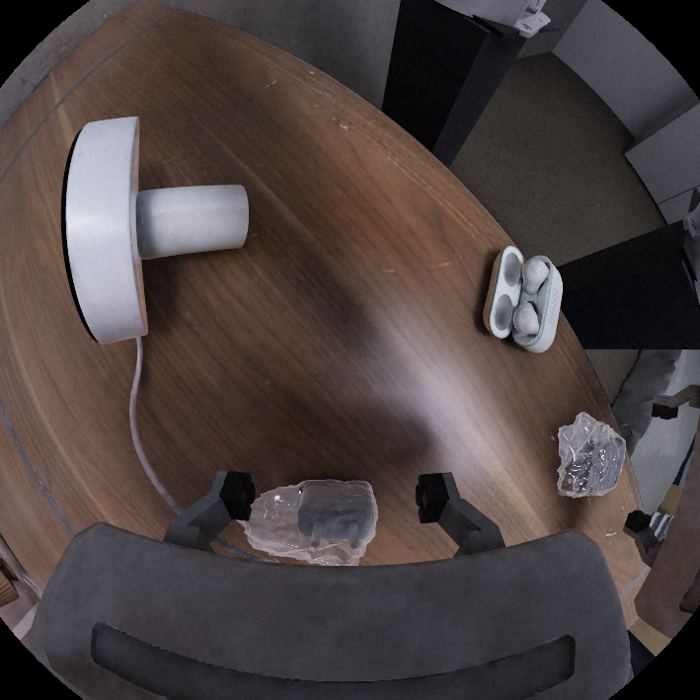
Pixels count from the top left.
**Question:** Of the white round lamp at (115, 233) and the earbud at (532, 276), which sits deeper in the scene?
**Answer:** Out of the white round lamp at (115, 233) and the earbud at (532, 276), the one further from the camera is the earbud.

**Question:** Of the spot at pixel (419, 431) and the spot at pixel (452, 508), which sits deeper in the scene?
**Answer:** Out of the spot at pixel (419, 431) and the spot at pixel (452, 508), the one further from the camera is the spot at pixel (419, 431).

**Question:** Of the spot at pixel (622, 500) and the white switch cord at (175, 506), which sits deeper in the scene?
**Answer:** Out of the spot at pixel (622, 500) and the white switch cord at (175, 506), the one further from the camera is the spot at pixel (622, 500).

**Question:** Of the adapter at (302, 522) and the spot at pixel (194, 524), which sits deeper in the scene?
**Answer:** Out of the adapter at (302, 522) and the spot at pixel (194, 524), the one further from the camera is the adapter at (302, 522).

